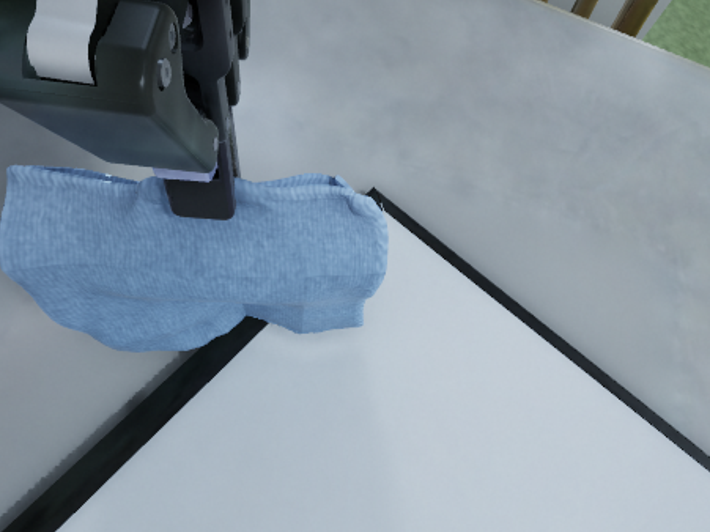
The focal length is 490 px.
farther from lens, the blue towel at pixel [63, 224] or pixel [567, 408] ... pixel [567, 408]
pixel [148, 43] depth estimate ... 0.096 metres
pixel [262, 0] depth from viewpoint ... 0.490 metres
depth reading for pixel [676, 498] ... 0.317 metres
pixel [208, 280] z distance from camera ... 0.227 metres
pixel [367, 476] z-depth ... 0.313 metres
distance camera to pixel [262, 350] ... 0.341 metres
